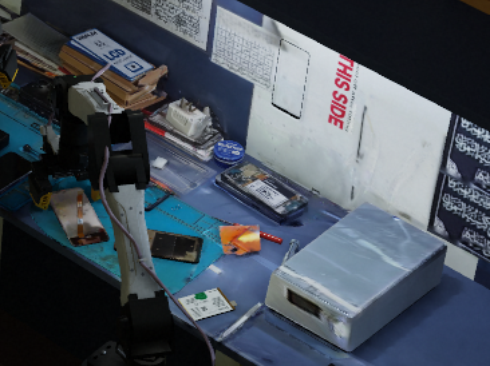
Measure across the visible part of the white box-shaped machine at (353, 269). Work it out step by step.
True size ≈ 19.4 cm
Endpoints: (324, 232), (392, 320)
Size in pixels = √((392 − 324)² + (320 − 232)²) = 111 px
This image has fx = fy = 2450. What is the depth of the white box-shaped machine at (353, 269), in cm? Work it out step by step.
Depth = focal length × true size ÷ size in pixels = 2450 × 19.4 ÷ 111 = 428.2 cm
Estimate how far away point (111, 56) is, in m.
4.623
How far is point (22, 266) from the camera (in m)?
5.183
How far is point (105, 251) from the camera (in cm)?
432.4
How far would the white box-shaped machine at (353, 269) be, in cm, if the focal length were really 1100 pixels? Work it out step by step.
Depth = focal length × true size ÷ size in pixels = 1100 × 19.4 ÷ 111 = 192.3 cm
